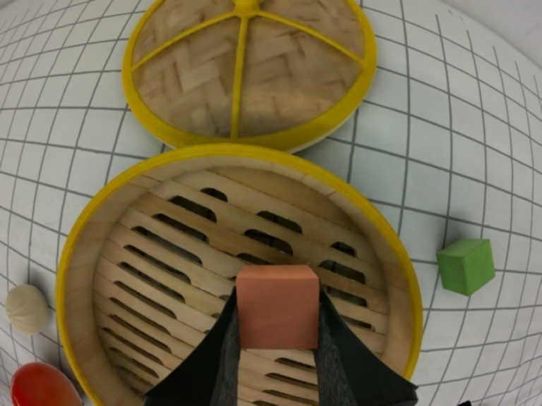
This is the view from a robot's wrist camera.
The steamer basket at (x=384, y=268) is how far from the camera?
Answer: It's about 144 millimeters away.
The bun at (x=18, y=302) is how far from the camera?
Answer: It's about 142 millimeters away.
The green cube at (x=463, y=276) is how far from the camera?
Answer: It's about 147 millimeters away.
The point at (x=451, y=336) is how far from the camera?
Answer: It's about 173 millimeters away.
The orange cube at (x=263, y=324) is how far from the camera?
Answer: It's about 102 millimeters away.
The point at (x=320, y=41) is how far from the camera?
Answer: It's about 163 millimeters away.
